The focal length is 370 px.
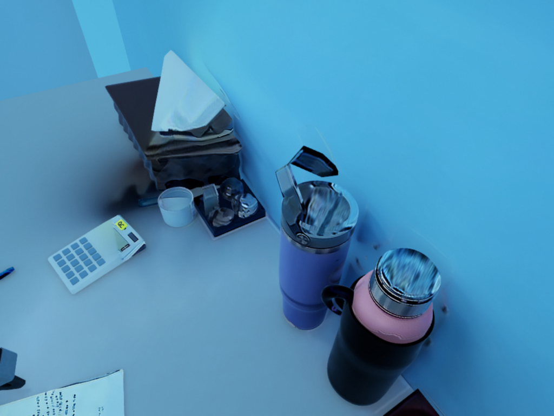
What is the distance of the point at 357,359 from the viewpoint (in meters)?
0.414

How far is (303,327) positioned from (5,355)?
378 millimetres

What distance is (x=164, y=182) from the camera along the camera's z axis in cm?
75.2

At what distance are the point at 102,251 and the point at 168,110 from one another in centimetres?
28.3

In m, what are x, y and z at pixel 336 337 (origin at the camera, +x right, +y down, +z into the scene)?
(0.076, 0.167, 0.474)

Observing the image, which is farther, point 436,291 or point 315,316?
point 315,316

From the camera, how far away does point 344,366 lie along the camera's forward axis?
454mm

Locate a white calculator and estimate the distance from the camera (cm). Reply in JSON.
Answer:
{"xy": [100, 246], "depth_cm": 65.5}

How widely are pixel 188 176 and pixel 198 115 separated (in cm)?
13.4

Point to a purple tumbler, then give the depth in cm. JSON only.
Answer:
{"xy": [311, 266], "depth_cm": 44.0}

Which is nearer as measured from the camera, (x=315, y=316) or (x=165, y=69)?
(x=315, y=316)

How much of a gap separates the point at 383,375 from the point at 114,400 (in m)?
0.357

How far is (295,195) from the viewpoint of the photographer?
1.393 feet

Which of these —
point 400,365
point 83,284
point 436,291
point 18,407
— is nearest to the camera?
point 436,291

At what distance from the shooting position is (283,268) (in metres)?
0.484

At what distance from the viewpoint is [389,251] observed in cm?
37.3

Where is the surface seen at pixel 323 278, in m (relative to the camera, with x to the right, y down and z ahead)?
(0.058, 0.088, 0.459)

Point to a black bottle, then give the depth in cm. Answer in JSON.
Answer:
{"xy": [369, 359], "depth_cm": 40.0}

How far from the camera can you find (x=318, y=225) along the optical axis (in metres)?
0.409

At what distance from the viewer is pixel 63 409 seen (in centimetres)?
48.9

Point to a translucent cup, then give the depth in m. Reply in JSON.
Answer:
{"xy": [173, 215], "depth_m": 0.685}
